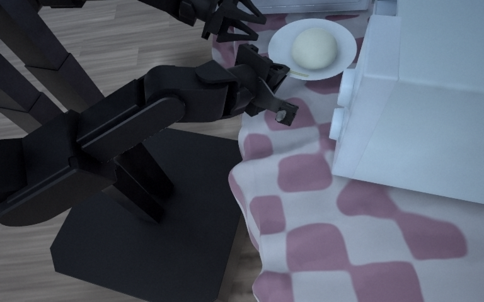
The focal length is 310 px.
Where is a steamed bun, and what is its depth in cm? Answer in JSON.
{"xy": [322, 52], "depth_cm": 54.0}
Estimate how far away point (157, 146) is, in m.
1.222
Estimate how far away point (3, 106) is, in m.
0.527
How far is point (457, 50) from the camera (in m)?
0.321
